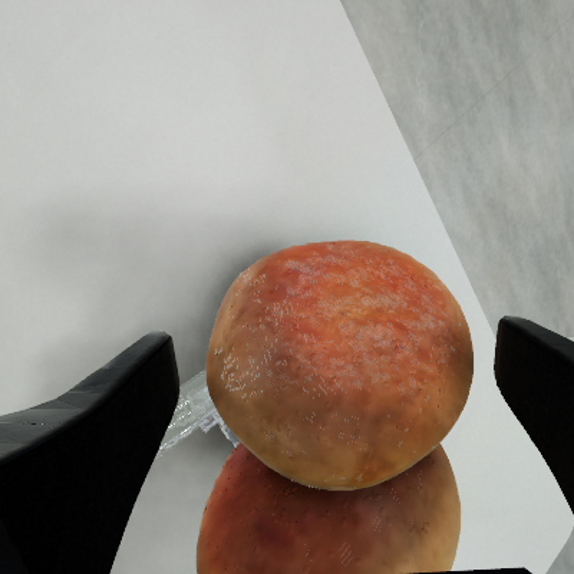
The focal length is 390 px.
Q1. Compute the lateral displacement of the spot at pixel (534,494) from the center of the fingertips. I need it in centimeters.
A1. right 17.7

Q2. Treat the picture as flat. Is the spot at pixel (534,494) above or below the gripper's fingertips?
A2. below

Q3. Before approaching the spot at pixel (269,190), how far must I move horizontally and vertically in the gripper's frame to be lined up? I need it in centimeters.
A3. left 2.5 / up 4.0

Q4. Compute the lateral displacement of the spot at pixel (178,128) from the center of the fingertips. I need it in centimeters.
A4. left 5.5

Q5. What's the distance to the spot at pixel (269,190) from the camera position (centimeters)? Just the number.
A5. 16.2

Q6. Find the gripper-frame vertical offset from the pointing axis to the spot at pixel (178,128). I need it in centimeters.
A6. up 6.4

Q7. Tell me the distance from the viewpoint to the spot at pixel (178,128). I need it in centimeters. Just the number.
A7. 14.1

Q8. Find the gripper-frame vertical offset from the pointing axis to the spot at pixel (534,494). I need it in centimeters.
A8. down 22.4

